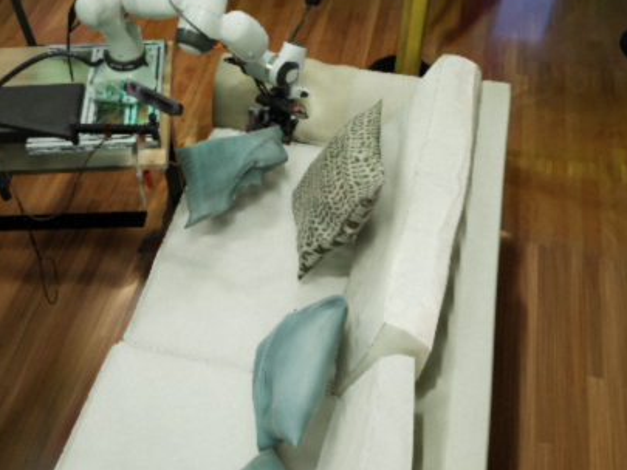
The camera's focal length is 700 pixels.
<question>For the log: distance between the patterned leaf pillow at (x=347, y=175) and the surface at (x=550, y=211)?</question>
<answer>about 1.36 m</answer>
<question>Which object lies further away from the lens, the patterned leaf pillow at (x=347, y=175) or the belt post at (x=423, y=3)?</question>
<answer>the belt post</answer>
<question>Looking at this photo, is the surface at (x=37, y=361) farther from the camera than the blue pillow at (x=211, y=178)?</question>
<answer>yes</answer>
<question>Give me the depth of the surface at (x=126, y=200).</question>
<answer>about 3.01 m</answer>
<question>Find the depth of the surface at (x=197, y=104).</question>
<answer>about 3.38 m</answer>
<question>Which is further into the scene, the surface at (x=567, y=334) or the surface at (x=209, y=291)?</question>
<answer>the surface at (x=567, y=334)</answer>
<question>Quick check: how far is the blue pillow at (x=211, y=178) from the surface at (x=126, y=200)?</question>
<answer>about 0.96 m</answer>
